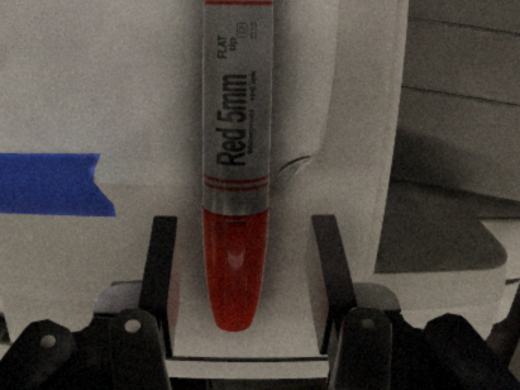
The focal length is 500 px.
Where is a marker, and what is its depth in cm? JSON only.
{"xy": [239, 85], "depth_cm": 14.5}
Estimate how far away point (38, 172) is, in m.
0.172
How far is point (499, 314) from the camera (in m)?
0.264
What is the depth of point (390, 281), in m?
0.195
